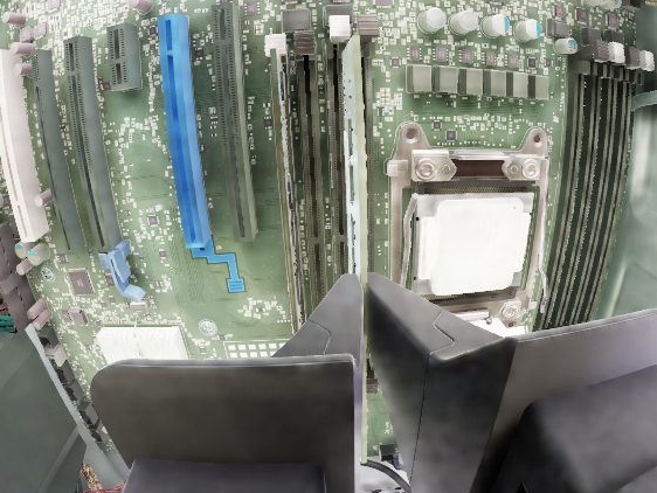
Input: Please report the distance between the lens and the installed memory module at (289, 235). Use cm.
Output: About 12.1 cm from the camera.
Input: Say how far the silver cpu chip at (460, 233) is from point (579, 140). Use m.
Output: About 0.071 m.
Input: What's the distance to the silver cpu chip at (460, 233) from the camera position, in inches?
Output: I'd say 5.8 in.
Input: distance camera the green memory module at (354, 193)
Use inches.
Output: About 3.8 in.
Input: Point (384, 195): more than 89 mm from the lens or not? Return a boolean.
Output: true
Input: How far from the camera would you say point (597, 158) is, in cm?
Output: Depth: 14.7 cm.
